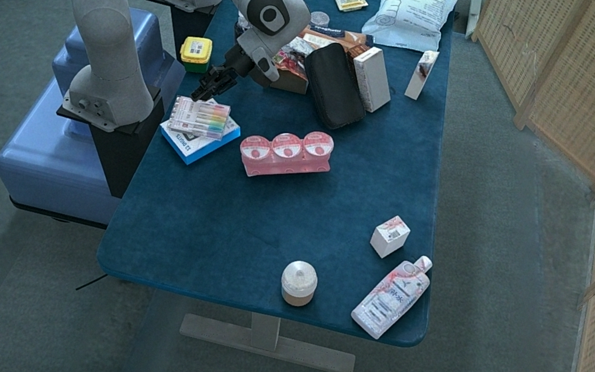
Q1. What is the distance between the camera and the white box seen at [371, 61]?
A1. 1.44 metres

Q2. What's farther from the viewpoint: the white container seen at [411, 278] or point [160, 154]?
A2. point [160, 154]

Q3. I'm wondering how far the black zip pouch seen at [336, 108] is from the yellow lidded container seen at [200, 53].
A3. 0.40 metres

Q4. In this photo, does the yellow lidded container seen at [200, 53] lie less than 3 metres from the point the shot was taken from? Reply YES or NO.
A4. YES

